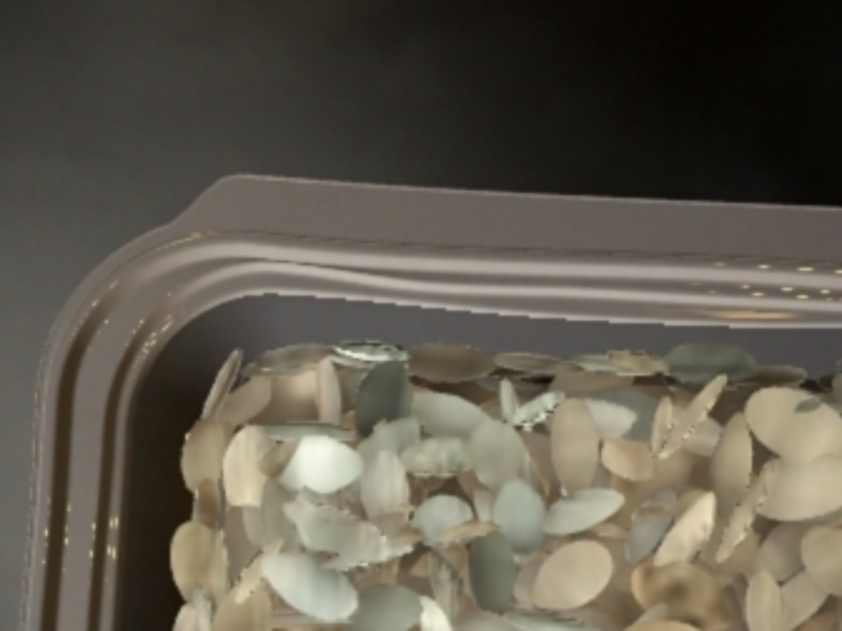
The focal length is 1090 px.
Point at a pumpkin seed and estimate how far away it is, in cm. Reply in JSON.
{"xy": [705, 612], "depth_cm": 17.7}
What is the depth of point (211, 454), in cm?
19.4
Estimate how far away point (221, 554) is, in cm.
18.5
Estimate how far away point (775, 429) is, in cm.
18.1
